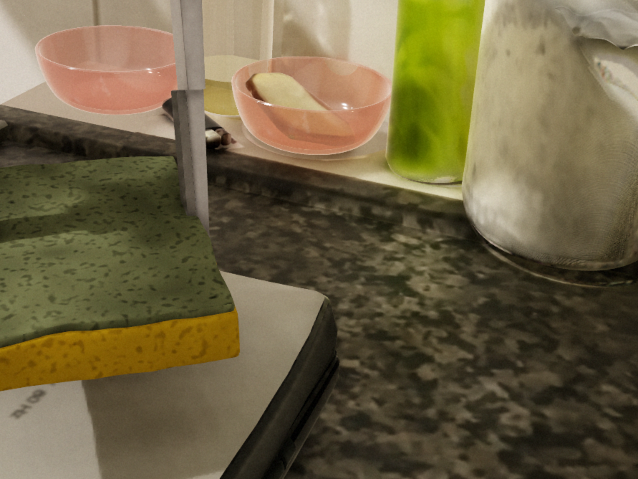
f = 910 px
### Which is closer to the camera if you compare the pink bowl at (x=351, y=91) and the surface at (x=513, y=411)? Answer in a sentence.
When the pink bowl at (x=351, y=91) and the surface at (x=513, y=411) are compared by distance to the camera, the closer is the surface at (x=513, y=411).

### What's the depth to the surface at (x=431, y=87)? Tell me briefly.
The depth at the surface at (x=431, y=87) is 59.7 cm.

### The surface at (x=431, y=87) to the pink bowl at (x=351, y=91), how far? Answer in a sentence.
Measured in 3D, the distance from the surface at (x=431, y=87) to the pink bowl at (x=351, y=91) is 13.1 cm.

### how far is it the surface at (x=556, y=426) to the surface at (x=476, y=327)
Answer in a sentence.
Measured in 3D, the distance from the surface at (x=556, y=426) to the surface at (x=476, y=327) is 8.4 cm.

### please estimate depth for the surface at (x=296, y=447)
Answer in a sentence.
The distance between the lens and the surface at (x=296, y=447) is 36.0 cm.

